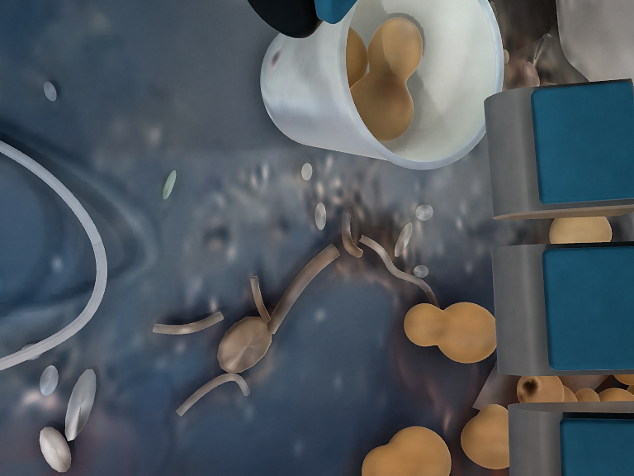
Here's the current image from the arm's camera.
### depth from camera for the spot at [631, 202]
A) 12.4 centimetres B) 8.6 centimetres
A) 12.4 centimetres

### Less than 44 centimetres between the lens and the dried brown plant at [239, 345]?
A) Yes B) No
A) Yes

### From this vantage point, how far off is the white charger cable at [20, 359]?
A) 33.2 centimetres B) 21.8 centimetres
B) 21.8 centimetres

